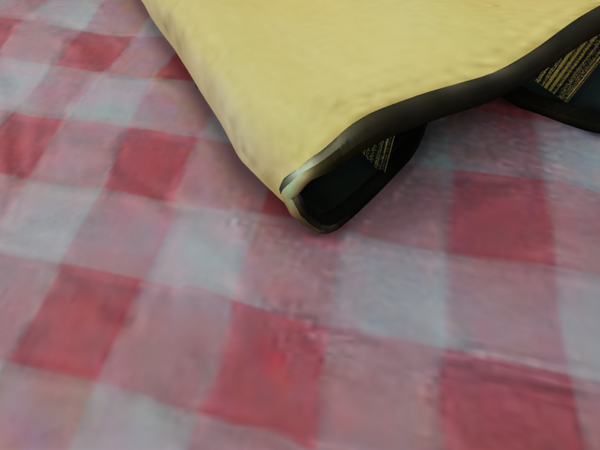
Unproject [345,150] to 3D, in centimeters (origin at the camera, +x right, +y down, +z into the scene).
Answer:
(1.1, -1.8, 8.4)

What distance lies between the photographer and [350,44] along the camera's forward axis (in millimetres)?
109

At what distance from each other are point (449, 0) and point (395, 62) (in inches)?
1.91

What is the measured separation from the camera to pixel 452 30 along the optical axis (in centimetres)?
10.4

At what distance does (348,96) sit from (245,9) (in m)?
0.064

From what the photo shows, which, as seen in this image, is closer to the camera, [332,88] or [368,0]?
[332,88]

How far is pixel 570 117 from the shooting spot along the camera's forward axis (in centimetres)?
12.8

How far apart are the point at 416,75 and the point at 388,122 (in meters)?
0.023

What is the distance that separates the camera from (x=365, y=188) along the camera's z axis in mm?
116

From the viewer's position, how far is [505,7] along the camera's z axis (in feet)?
0.376

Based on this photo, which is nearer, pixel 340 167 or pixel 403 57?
pixel 403 57

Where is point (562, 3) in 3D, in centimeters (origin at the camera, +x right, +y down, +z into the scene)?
(8.7, -7.4, 11.4)

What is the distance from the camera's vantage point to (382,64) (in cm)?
10.0

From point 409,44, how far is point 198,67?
0.070 m

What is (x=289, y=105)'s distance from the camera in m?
0.097

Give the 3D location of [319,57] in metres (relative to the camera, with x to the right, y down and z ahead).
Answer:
(0.006, -0.052, 0.107)

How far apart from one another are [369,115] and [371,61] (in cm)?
2.8

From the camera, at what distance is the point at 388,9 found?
0.120 m

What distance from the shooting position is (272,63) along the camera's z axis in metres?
0.108

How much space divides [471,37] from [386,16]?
3.1cm

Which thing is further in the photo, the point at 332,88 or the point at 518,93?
the point at 518,93
